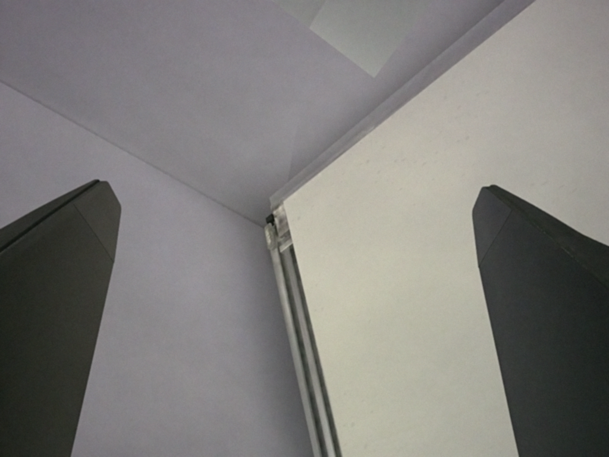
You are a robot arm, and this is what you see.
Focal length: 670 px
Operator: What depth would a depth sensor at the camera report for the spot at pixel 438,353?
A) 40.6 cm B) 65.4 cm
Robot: B
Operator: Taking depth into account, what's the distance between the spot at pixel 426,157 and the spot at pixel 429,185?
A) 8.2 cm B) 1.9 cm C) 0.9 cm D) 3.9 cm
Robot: D
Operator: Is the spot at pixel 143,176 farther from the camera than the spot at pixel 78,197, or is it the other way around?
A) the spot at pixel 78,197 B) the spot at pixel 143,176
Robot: B
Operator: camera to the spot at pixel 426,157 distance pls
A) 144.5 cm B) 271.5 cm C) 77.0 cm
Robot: C
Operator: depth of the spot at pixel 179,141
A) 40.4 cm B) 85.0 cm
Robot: B
